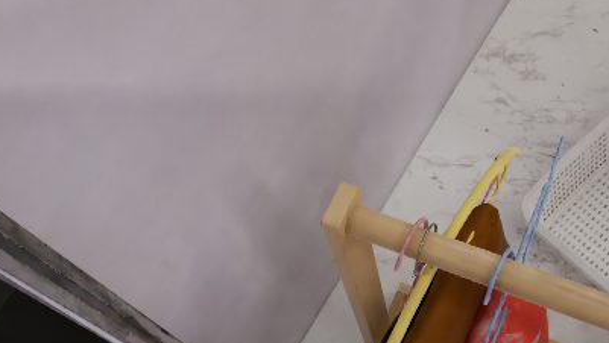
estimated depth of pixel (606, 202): 1196 mm
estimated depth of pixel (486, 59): 1384 mm
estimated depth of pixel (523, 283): 585 mm
